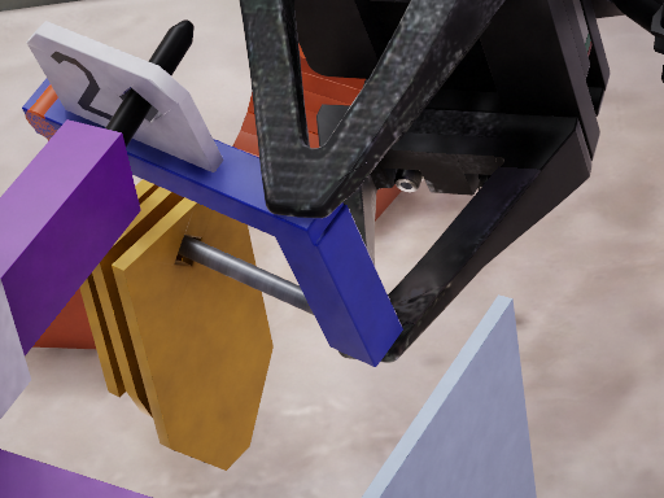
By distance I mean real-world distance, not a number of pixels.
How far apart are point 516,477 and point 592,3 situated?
0.165 m

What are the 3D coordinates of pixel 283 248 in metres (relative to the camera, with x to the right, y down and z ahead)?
(-0.011, 0.000, 0.503)

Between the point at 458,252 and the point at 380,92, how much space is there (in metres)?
0.063

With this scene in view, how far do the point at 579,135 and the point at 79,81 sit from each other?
0.128 metres

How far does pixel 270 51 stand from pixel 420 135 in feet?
0.242

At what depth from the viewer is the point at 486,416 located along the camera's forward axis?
1.377ft

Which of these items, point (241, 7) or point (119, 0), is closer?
point (241, 7)

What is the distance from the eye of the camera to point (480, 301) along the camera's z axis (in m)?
0.690

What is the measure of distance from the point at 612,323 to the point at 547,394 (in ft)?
0.112

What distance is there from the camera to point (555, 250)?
703mm

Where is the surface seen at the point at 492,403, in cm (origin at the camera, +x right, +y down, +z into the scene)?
(2.9, 2.8, 42.0)

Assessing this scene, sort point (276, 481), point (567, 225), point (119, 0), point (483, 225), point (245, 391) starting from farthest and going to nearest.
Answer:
1. point (119, 0)
2. point (567, 225)
3. point (276, 481)
4. point (245, 391)
5. point (483, 225)

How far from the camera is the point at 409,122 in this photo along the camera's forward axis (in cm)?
49.6

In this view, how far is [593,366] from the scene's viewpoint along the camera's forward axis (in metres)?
0.665

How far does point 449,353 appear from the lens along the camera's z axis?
0.676m

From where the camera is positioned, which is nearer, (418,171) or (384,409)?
(418,171)

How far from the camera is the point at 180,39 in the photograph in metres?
0.502

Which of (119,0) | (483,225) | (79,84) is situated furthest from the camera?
(119,0)

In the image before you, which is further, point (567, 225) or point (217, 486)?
point (567, 225)

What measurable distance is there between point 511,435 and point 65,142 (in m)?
0.116

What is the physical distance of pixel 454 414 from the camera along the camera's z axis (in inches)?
15.98

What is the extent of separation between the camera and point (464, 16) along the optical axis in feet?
1.630

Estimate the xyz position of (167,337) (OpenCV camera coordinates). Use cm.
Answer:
(-4.0, 2.2, 56.4)
